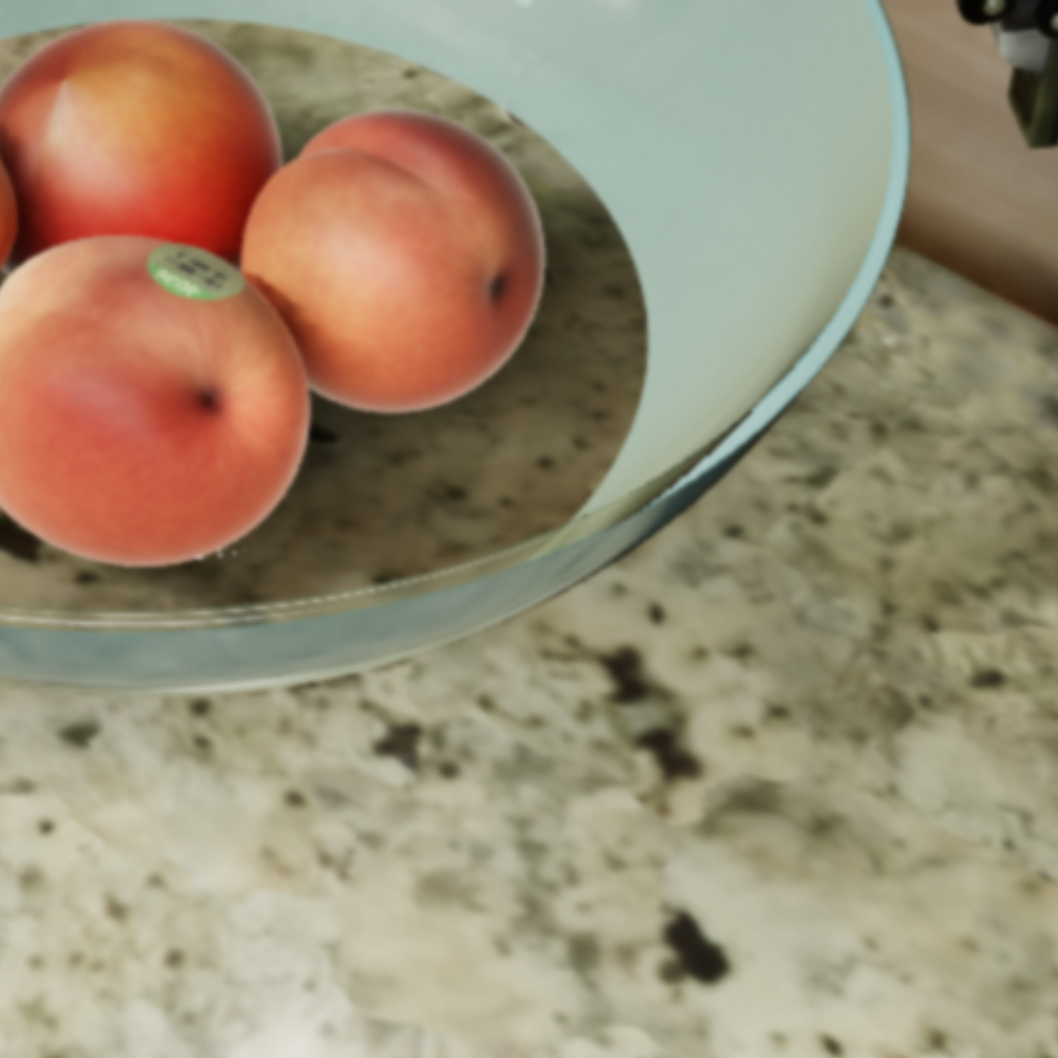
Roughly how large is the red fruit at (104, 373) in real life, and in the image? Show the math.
True span ≈ 6.9 cm
Edge pixels: (8, 278), (255, 524)
Apparent span = √((255 - 8)² + (524 - 278)²) = 349 px
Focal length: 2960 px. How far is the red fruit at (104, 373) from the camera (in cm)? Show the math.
Distance = focal length · true span / apparent span = 2960 · 6.9 / 349 = 58.5 cm
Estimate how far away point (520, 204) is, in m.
0.617
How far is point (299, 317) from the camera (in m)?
0.604
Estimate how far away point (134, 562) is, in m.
0.583
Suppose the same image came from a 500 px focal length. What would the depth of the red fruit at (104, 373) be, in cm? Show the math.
Distance = focal length · true span / apparent span = 500 · 6.9 / 349 = 9.9 cm
